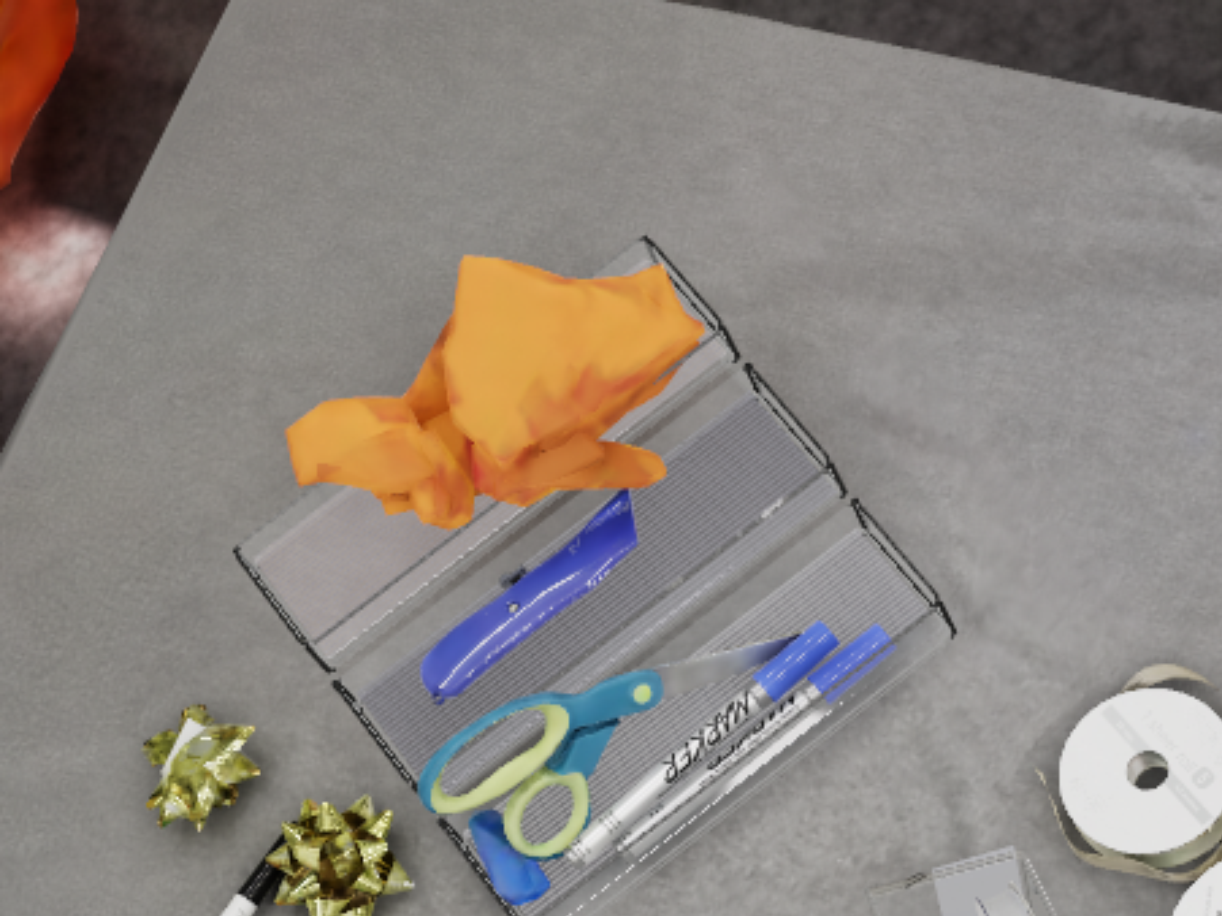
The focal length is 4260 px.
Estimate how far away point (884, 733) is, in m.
2.032
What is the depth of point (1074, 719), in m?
2.003
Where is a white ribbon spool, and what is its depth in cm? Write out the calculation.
Location: (1101, 798)
Edge pixels: (1134, 872), (1175, 664)
Size in the image = √((1175 − 1134)² + (872 − 664)²) = 212 px
Physical size ≈ 10.4 cm
Depth = focal length × physical size ÷ size in the image = 4260 × 10.4 ÷ 212 = 209.0 cm
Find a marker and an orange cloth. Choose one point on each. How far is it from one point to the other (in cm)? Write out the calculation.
Marker: at (713, 735), depth ≈ 203.0 cm
Orange cloth: at (605, 340), depth ≈ 202.2 cm
Gap across the image ≈ 19.5 cm
Depth gap = 203.0 − 202.2 = 0.8 cm
Distance = √(gap across the image² + depth gap²) = √(19.5² + 0.8²) = 19.5 cm
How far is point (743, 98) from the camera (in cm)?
221.3
